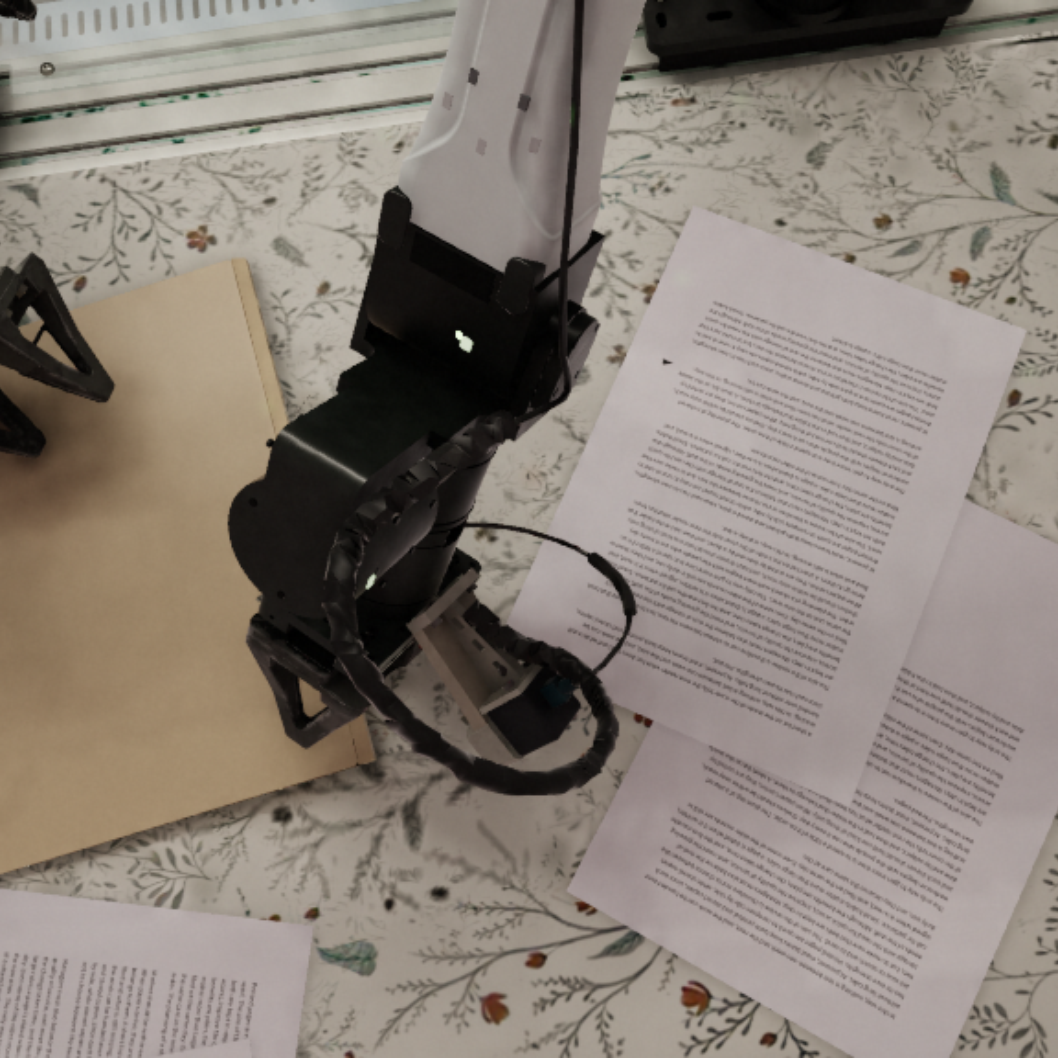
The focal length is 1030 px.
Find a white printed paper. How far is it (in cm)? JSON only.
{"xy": [1035, 676], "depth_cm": 56.3}
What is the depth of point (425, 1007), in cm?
54.4
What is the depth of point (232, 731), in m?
0.565
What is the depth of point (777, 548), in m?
0.582
